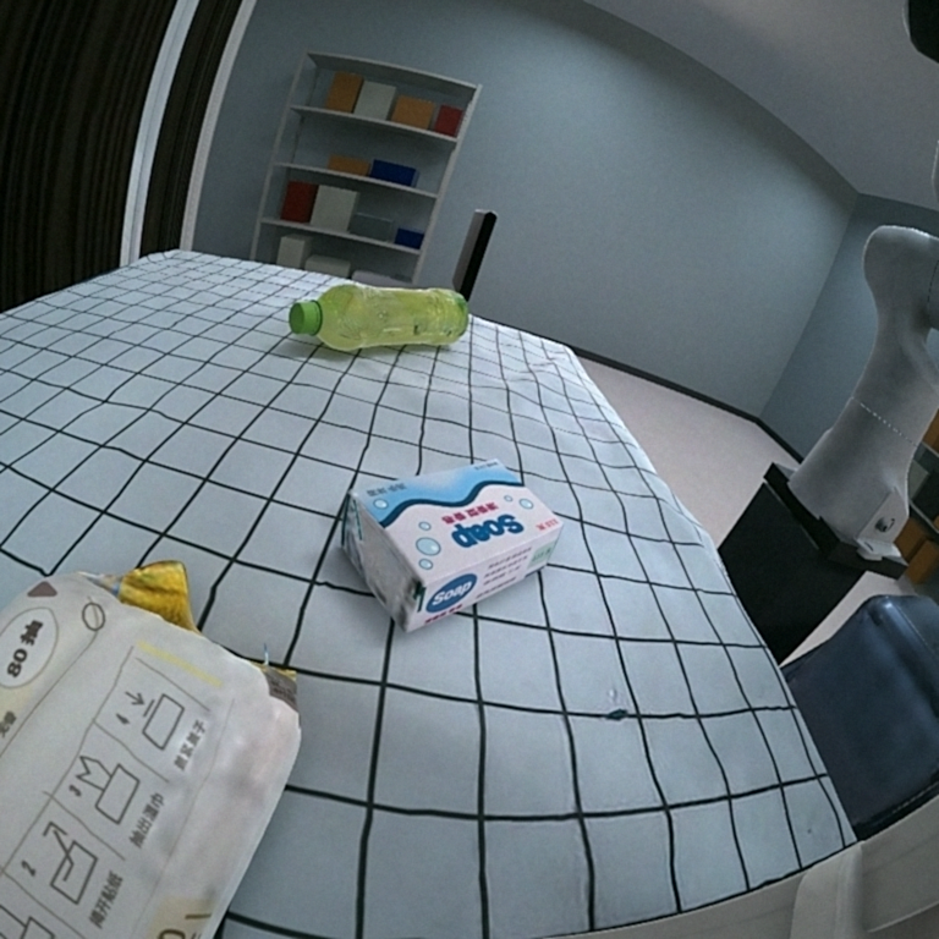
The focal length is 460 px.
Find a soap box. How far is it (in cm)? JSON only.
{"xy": [432, 563], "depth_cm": 18.0}
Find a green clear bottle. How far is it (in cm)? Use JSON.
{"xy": [432, 313], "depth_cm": 46.6}
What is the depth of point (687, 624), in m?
0.24
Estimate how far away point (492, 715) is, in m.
0.16
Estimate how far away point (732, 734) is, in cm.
17.8
